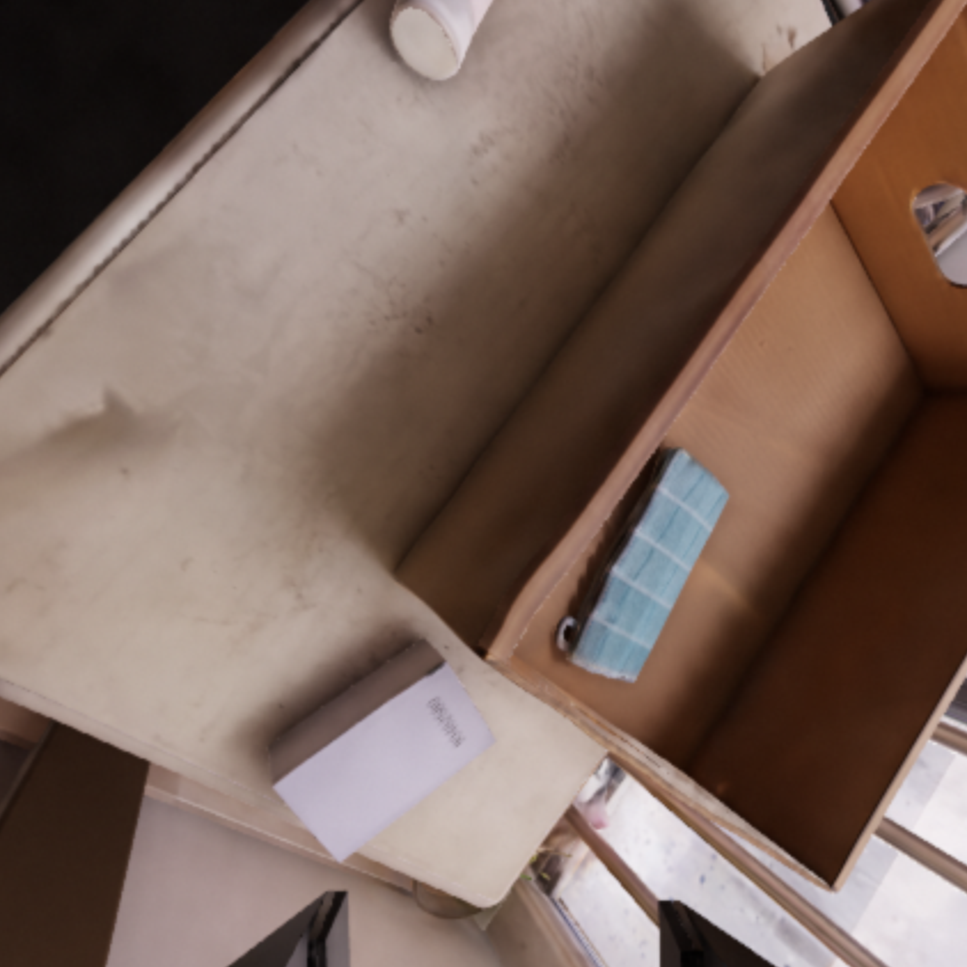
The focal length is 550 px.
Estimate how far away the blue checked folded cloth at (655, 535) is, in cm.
31.5
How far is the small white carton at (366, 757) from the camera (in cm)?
23.5
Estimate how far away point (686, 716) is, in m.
0.370
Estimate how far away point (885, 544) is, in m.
0.370
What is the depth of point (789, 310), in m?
0.342
